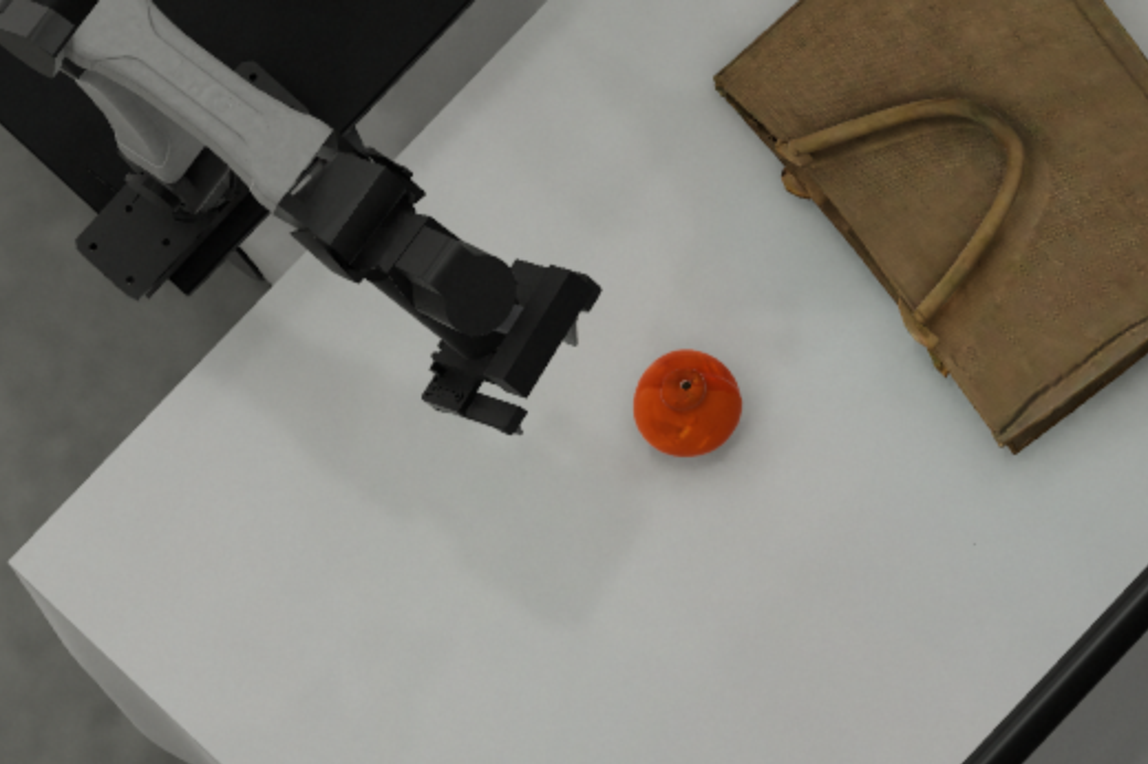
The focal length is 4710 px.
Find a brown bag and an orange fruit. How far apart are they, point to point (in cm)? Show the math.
Brown bag: at (1085, 261), depth ≈ 359.7 cm
Orange fruit: at (696, 420), depth ≈ 359.2 cm
Offset across the image ≈ 32.1 cm
Depth offset = 359.7 − 359.2 = 0.5 cm
Total distance = √(offset across the image² + depth offset²) = √(32.1² + 0.5²) = 32.1 cm
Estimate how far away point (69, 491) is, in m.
4.46
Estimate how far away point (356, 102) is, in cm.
364.8
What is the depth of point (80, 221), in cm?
450.6
